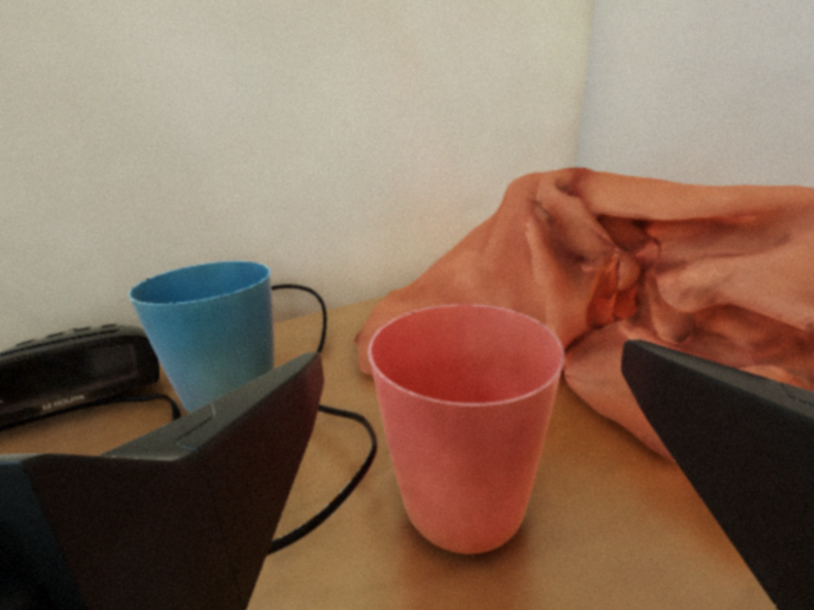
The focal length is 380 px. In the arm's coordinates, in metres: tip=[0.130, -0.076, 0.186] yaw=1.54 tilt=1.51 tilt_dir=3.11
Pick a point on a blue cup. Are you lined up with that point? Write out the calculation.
Blue cup: pixel (210, 301)
Spot straight below the gripper: (465, 589)
Gap right in the image ≈ -0.129 m
Gap up in the image ≈ 0.092 m
Image right, in the arm's axes = (cos(yaw), sin(yaw)) = (cos(1.54), sin(1.54)) = (0.031, 1.000)
Image up, in the arm's axes = (-sin(yaw), cos(yaw)) = (-1.000, 0.031)
Move = gap right * image right + gap up * image up = -0.129 * (0.031, 1.000) + 0.092 * (-1.000, 0.031) = (-0.096, -0.126) m
Goal = tip + move = (0.130, -0.076) + (-0.096, -0.126) = (0.034, -0.202) m
Length of the move = sqrt((-0.096)^2 + (-0.126)^2) = 0.158 m
Lined up (within 0.02 m)? 0.158 >= 0.02, so no
